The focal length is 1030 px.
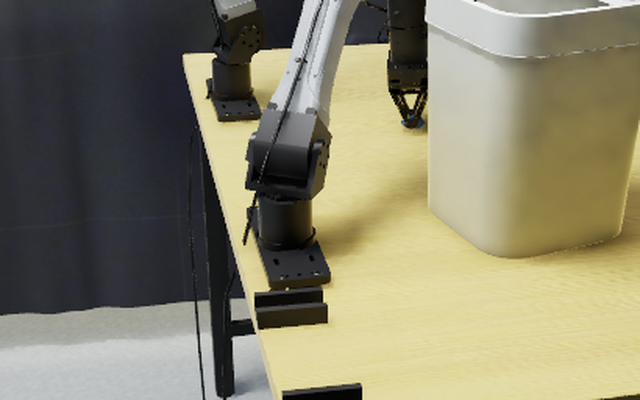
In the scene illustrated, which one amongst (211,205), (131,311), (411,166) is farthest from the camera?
(131,311)

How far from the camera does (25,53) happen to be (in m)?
2.106

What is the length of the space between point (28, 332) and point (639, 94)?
173.6 cm

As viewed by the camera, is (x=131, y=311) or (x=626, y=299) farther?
(x=131, y=311)

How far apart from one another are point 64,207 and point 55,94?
0.823ft

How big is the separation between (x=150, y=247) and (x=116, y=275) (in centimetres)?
10.5

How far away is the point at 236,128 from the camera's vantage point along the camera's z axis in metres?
1.588

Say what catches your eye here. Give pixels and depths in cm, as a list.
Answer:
- white garbage bin [553, 128]: 112.1 cm

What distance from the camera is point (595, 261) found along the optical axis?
3.864 feet

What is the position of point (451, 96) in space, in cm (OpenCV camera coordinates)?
(15.3, -12.0, 119.2)

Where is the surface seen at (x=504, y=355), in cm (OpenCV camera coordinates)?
(18.1, 15.2, 100.0)

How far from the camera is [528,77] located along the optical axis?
108.5 cm

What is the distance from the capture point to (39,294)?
2328mm

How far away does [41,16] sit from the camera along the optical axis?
6.865 feet

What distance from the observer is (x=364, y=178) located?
1406 millimetres

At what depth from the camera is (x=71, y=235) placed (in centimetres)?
228.2

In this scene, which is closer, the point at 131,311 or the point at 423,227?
the point at 423,227

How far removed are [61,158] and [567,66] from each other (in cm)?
138.1
